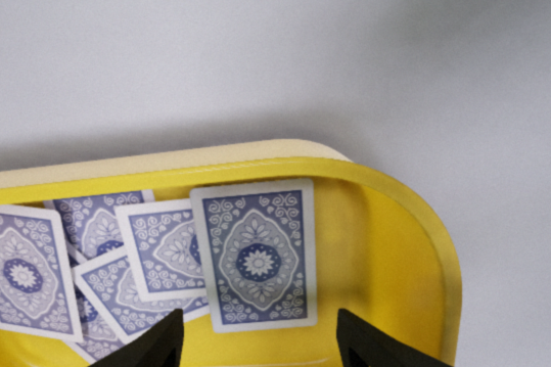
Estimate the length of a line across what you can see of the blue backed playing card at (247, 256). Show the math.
Real size ≈ 5.7 cm
Opposite edges: (201, 261), (315, 251)
Apparent size = √((315 − 201)² + (261 − 251)²) = 114 px
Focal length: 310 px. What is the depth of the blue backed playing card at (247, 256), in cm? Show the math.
Depth = focal length × real size / apparent size = 310 × 5.7 / 114 = 15.5 cm
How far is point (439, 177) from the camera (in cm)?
14.3
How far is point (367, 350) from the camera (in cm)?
9.8
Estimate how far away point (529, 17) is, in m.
0.119
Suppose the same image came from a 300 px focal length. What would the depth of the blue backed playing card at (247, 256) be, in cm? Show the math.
Depth = focal length × real size / apparent size = 300 × 5.7 / 114 = 15.0 cm
